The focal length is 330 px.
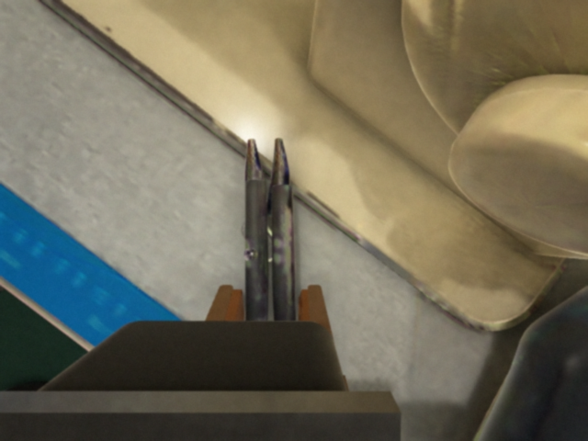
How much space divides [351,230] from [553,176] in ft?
0.294

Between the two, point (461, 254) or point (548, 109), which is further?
point (461, 254)

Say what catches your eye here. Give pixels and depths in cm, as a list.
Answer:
- dark grey thread snips (253, 178): 11.6 cm

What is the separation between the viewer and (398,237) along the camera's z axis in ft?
0.440

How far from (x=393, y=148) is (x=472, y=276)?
0.062 m

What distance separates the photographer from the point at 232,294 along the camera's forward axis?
10.3 centimetres

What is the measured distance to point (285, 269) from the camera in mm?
109

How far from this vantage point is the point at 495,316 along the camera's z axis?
0.135 meters

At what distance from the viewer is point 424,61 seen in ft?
0.207

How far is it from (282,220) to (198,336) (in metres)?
0.081

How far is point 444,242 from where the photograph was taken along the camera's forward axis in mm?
135

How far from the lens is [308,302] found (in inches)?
3.93

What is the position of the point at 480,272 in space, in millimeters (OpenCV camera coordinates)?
(76, 21, 135)

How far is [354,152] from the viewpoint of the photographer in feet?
0.441

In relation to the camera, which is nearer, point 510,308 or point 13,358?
point 510,308

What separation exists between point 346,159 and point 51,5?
0.135 m

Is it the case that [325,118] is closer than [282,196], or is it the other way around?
[282,196]

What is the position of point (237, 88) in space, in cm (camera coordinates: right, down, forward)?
(-2.3, -5.4, 13.3)
